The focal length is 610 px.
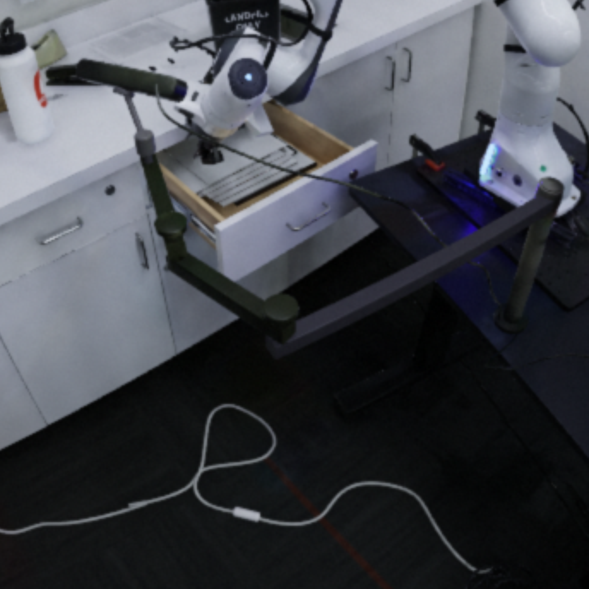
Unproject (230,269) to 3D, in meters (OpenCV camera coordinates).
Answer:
(-0.125, -0.049, 1.190)

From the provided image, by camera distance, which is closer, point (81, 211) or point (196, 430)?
point (81, 211)

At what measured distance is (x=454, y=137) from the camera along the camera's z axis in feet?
7.16

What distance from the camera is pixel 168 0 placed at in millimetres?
1674

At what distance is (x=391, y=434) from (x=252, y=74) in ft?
3.75

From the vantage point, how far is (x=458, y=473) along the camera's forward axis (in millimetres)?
1639

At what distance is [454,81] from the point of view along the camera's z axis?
196.7cm

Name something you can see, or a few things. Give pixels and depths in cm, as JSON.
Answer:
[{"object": "cupboard door", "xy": [74, 303], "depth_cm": 138.1}]

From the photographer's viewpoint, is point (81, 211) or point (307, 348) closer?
point (81, 211)

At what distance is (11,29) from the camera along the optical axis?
105.3cm

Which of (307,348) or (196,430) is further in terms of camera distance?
(307,348)

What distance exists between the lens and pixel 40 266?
4.083ft

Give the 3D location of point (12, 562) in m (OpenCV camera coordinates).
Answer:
(-0.690, 0.750, 1.413)

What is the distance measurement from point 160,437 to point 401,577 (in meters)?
0.78

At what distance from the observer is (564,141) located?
134.5 centimetres

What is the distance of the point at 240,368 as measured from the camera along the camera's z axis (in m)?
1.88

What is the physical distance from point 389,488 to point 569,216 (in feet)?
2.83

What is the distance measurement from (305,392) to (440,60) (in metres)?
1.11
